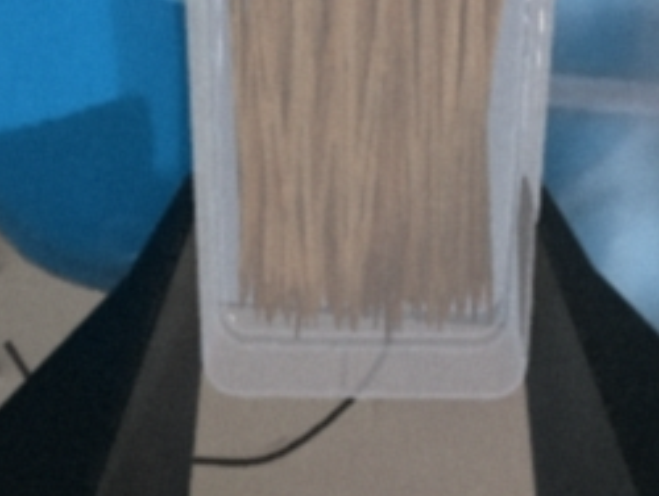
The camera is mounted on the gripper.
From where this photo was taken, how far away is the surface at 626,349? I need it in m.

0.118 meters, roughly.

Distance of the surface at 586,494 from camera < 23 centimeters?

yes

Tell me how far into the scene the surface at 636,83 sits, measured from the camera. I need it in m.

Around 0.196 meters.

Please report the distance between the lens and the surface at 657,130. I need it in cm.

Maybe 20.0 centimeters.

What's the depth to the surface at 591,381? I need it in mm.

Estimated at 116 millimeters.

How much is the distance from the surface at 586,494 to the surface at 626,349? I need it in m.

Estimated: 0.020 meters.

